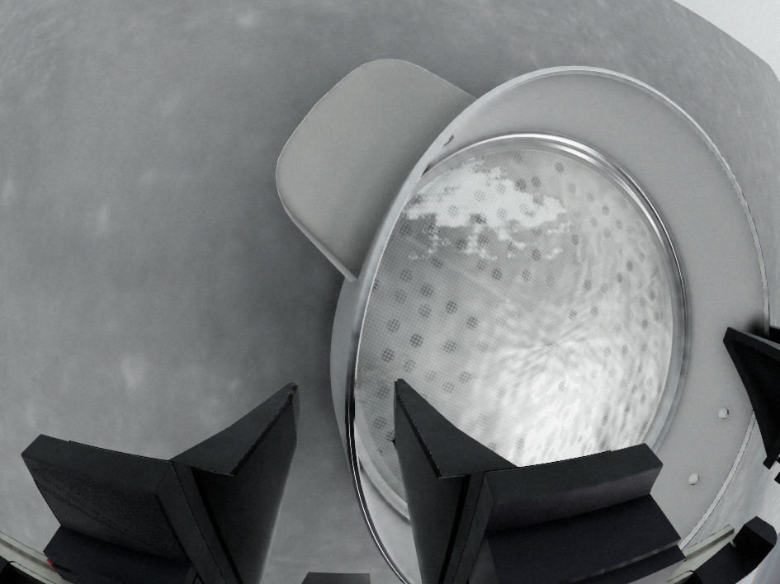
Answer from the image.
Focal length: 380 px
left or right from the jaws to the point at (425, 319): Right
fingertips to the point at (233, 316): 77 millimeters
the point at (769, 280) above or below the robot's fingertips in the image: Above
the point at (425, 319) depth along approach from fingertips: 59 millimeters
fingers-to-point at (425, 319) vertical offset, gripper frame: 4 millimeters up
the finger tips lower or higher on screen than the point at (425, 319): Lower
